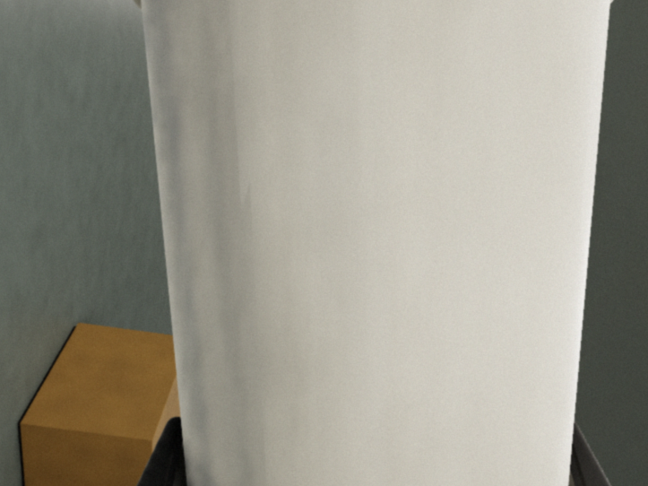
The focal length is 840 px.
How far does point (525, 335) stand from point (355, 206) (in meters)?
0.03

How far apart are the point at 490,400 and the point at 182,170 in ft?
0.16

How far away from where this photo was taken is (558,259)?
109mm

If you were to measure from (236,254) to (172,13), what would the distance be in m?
0.03

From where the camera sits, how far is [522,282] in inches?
4.10

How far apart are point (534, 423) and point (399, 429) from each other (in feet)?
0.06

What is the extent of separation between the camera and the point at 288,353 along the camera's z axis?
0.10 meters

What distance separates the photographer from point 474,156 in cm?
10.1

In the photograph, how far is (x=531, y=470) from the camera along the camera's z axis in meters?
0.11

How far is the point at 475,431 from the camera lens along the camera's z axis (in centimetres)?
10.1

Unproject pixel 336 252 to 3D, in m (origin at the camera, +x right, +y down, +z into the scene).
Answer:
(0.001, 0.001, 0.100)

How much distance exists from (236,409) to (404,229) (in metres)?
0.03

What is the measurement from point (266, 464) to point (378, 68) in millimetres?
50

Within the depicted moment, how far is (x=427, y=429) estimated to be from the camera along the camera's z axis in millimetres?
100

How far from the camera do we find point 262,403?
104 millimetres

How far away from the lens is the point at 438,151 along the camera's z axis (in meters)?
0.10

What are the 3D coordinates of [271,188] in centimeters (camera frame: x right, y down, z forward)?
(-0.6, -0.7, 10.2)

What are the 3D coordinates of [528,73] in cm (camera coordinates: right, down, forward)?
(2.5, -2.1, 10.4)
